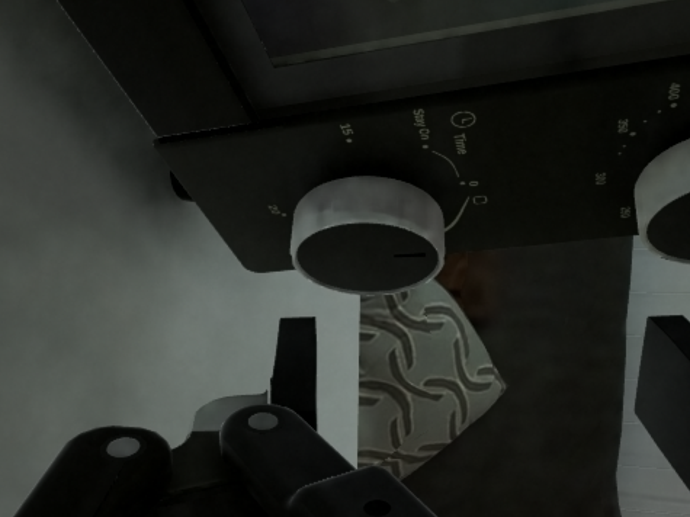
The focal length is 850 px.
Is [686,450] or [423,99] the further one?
[423,99]

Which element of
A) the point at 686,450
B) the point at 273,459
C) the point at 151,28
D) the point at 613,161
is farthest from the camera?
the point at 613,161

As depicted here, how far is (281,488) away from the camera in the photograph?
0.332 feet

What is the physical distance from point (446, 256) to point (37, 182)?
120.9cm

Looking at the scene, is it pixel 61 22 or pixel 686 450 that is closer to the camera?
pixel 686 450

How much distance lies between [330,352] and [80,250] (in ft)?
0.686

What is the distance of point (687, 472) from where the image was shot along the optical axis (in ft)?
0.469

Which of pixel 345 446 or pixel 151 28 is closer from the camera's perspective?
pixel 151 28

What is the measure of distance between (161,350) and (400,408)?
40.54 inches

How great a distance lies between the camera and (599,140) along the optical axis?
203mm

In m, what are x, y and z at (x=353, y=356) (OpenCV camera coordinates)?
(0.005, 0.052, 0.450)

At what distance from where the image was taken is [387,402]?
1249mm

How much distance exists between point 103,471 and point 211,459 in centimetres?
1.7

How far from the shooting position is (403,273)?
8.96 inches

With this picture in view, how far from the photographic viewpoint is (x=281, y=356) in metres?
0.142

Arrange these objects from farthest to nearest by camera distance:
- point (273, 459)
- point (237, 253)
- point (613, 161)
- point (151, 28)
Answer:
point (237, 253) > point (613, 161) > point (151, 28) > point (273, 459)

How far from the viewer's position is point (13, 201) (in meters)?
0.194

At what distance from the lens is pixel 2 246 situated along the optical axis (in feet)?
0.626

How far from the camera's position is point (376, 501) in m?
0.091

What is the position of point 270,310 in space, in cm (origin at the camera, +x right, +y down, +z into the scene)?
(-3.0, 2.1, 34.0)

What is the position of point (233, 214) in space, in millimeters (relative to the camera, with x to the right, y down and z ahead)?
(-31, -12, 238)

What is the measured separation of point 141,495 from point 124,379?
140 millimetres

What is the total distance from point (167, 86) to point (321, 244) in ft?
0.179
